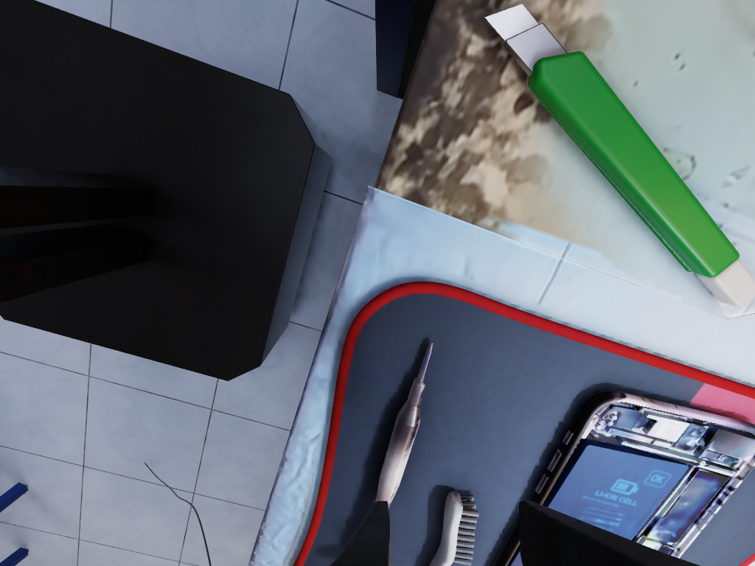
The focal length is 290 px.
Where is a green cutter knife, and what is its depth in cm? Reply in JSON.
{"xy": [658, 189], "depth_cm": 9.1}
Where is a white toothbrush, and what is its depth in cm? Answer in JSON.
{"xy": [453, 537], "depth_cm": 12.7}
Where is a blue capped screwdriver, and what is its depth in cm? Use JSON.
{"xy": [398, 460], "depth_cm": 11.7}
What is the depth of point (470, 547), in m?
0.13
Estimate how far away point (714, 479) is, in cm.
12.5
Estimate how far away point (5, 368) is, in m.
0.95
